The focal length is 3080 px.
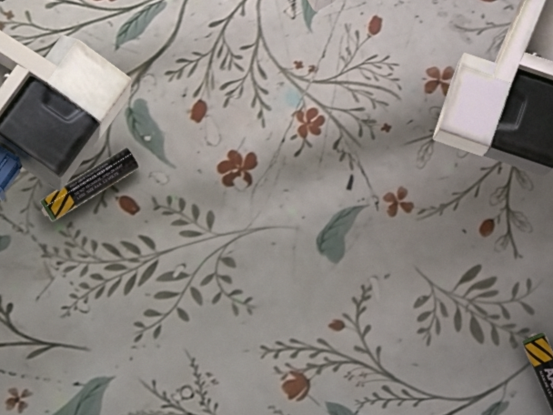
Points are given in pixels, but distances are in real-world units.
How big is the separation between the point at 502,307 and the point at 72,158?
10.36 inches

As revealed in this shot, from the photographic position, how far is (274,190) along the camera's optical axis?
1291 millimetres

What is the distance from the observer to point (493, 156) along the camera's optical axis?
44.68 inches

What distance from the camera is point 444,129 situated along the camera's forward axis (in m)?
1.12

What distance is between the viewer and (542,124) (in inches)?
43.96

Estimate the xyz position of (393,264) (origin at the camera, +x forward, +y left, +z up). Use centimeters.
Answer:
(129.0, -4.9, -2.4)

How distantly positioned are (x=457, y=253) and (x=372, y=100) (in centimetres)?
7.4

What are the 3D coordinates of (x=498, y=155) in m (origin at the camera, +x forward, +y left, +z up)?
(1.129, -0.081, 0.019)

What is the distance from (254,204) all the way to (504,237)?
0.347ft

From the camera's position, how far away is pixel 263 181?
1.29 meters

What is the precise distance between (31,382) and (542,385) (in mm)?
211

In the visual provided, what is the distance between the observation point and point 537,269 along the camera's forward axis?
1.29m

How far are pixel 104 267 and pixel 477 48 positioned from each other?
183 millimetres

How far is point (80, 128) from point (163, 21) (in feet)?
0.69

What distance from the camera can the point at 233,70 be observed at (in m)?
1.30

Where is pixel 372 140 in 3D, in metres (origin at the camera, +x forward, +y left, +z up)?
(1.297, -0.040, 0.028)

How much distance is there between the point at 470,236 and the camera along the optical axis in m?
1.29

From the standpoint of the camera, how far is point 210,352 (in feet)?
4.20
